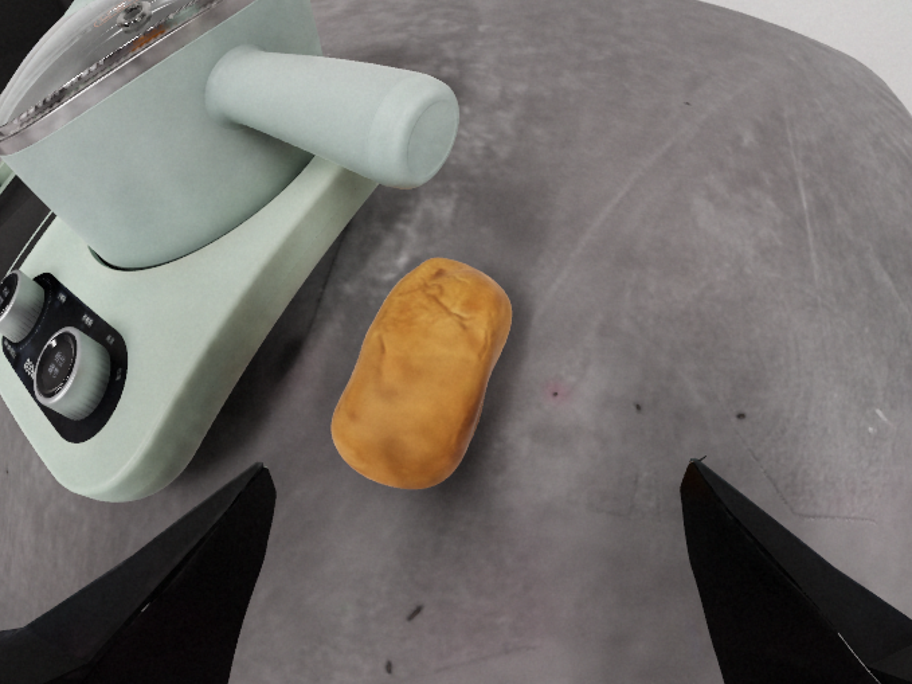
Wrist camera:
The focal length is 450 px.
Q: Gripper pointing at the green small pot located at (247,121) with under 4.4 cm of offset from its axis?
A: No
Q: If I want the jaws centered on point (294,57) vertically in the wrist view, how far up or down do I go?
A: 9.3 cm up
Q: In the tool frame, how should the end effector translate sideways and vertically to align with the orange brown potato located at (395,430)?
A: 2.5 cm left, 1.7 cm down
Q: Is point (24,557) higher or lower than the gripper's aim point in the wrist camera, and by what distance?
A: 11.2 cm down
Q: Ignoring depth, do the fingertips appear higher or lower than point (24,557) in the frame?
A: Higher
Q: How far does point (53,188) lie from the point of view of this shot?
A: ~10.5 cm
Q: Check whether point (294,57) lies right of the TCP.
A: No
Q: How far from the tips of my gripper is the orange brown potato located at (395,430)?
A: ~5.0 cm
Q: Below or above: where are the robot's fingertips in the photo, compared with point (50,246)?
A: Below
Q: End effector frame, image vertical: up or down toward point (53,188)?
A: Up
